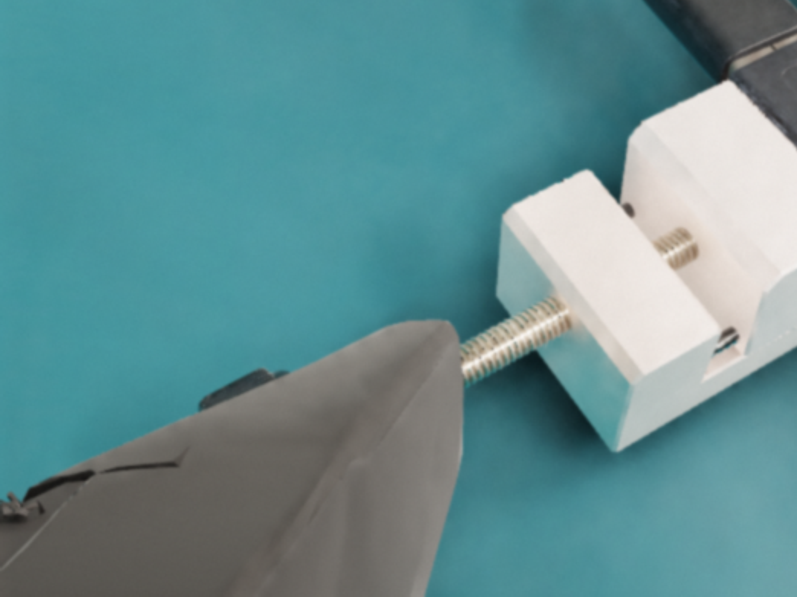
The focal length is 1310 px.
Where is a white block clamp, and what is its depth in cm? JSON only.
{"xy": [733, 203], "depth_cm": 13.9}
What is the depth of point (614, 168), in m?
0.175
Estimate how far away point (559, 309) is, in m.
0.136
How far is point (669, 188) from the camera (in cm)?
14.2
